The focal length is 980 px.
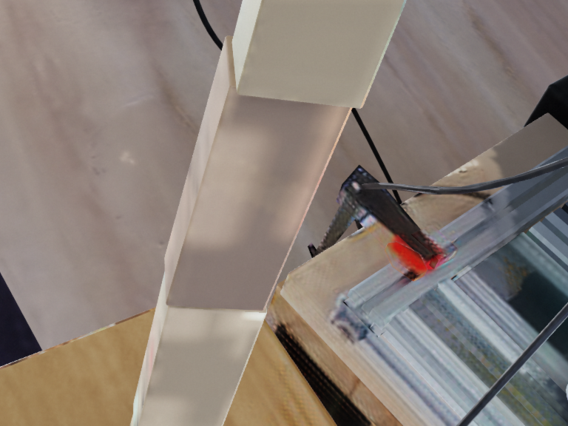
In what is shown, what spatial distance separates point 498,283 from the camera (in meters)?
0.782

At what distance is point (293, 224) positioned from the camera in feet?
0.714

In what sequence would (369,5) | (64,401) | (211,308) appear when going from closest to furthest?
(369,5) → (211,308) → (64,401)

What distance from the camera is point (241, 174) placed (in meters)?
0.203

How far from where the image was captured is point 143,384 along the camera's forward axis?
28.0 centimetres

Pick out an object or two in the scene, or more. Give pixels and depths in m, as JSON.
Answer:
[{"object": "wooden block", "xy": [251, 242], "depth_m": 0.222}]

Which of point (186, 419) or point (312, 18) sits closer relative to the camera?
point (312, 18)

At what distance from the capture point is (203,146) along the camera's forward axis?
20.5 centimetres

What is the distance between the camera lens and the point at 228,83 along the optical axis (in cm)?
18.5

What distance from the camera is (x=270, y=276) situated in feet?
0.764

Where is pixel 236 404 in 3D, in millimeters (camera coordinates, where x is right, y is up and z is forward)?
(-19, -78, 399)

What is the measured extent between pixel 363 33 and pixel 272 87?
20 mm

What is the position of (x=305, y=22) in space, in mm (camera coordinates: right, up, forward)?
(4, 33, 169)

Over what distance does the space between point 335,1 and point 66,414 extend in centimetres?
25.8

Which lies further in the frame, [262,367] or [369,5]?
[262,367]

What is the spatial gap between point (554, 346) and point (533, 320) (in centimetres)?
2.6

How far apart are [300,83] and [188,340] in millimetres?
95

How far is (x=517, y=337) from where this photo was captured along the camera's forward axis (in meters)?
0.751
